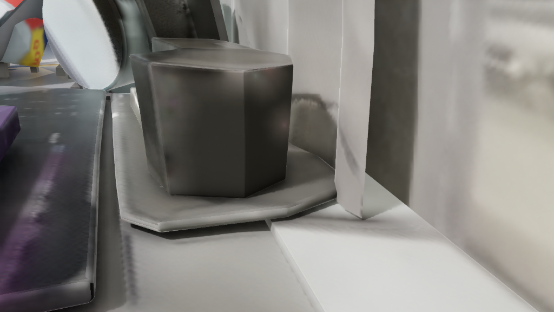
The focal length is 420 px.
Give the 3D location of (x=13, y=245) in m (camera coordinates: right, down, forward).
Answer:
(-0.071, 0.024, 0.112)

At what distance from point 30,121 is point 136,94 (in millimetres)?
55

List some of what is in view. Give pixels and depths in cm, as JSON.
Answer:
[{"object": "grey faceted block", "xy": [245, 167], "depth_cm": 14.6}, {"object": "colourful packet", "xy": [33, 37], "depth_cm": 34.0}]

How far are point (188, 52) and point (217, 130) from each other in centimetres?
4.4

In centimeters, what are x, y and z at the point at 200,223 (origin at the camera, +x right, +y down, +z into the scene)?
(-2.5, 2.2, 13.7)

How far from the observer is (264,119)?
148 mm

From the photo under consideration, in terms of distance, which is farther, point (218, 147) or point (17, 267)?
point (218, 147)

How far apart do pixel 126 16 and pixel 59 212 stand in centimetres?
17.6

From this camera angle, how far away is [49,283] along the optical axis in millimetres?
99

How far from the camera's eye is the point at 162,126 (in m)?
0.14

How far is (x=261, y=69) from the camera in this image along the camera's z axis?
5.55 inches

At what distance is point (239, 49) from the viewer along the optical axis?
18.1cm

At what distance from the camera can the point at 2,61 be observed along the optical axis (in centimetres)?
33.4

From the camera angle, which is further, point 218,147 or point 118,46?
point 118,46

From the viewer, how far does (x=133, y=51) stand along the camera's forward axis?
10.89 inches

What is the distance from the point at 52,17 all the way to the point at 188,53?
0.614 ft

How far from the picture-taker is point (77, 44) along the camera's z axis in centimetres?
28.9

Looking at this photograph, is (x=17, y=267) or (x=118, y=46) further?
(x=118, y=46)
